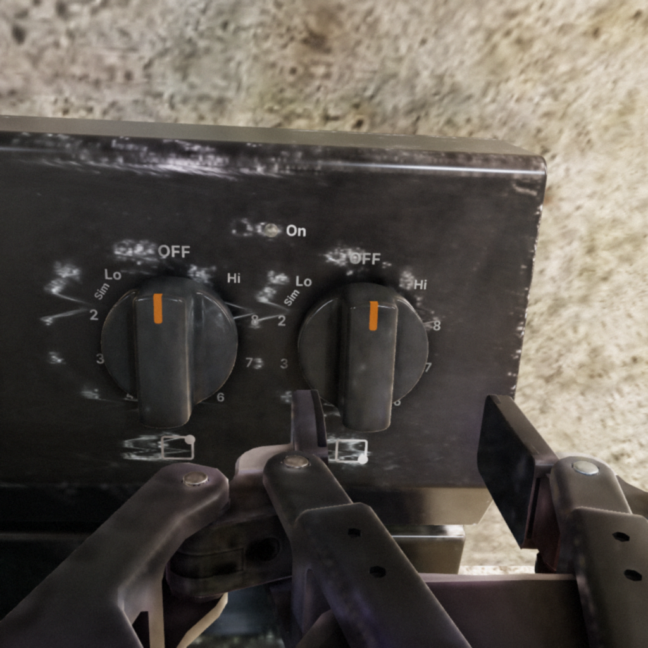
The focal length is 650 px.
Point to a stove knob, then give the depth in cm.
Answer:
(156,354), 22.3 cm

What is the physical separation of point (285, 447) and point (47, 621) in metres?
0.06

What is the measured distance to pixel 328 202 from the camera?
0.25 metres

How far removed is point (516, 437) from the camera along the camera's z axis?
14.7 cm

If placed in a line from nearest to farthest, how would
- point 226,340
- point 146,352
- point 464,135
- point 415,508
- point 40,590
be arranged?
point 40,590 → point 146,352 → point 226,340 → point 415,508 → point 464,135

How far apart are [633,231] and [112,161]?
0.27 metres

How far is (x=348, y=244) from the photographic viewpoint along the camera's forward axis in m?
0.25

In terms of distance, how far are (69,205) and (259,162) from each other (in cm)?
7.2

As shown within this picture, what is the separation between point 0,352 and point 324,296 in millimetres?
130

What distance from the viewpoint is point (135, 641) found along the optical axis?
81 millimetres

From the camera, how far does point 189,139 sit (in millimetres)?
243

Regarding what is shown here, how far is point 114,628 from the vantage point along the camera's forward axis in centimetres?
8.2

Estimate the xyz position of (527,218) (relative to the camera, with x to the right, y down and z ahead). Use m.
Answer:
(0.079, -0.041, 0.252)

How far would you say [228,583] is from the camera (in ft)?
0.39

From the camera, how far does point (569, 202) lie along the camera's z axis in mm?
345

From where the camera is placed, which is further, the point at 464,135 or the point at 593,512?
the point at 464,135

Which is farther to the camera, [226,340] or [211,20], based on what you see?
[211,20]

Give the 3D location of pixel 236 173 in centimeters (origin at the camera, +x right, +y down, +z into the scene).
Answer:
(-3.2, -5.6, 24.1)
